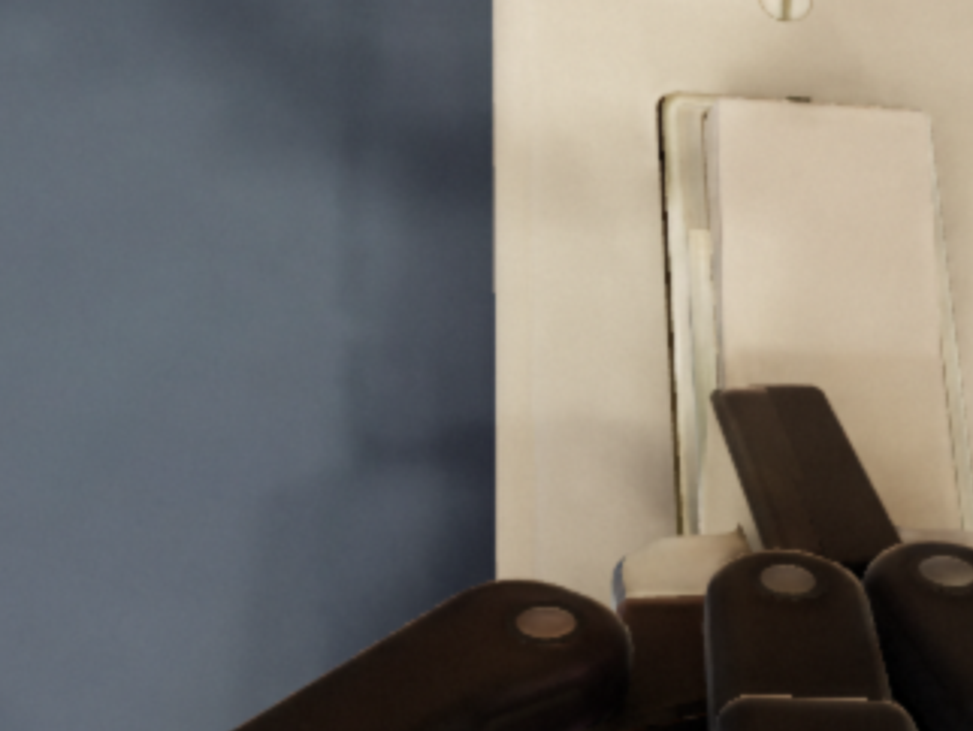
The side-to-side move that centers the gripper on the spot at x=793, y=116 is 9 millimeters to the right.
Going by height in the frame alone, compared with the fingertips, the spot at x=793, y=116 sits higher.
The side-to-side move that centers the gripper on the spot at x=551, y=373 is 20 millimeters to the left.
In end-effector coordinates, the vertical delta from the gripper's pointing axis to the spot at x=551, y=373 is 5 millimeters up.
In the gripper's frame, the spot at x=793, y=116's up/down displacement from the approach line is 28 millimeters up.
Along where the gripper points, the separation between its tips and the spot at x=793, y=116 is 37 millimeters.
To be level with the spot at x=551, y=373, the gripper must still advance 17 millimeters.
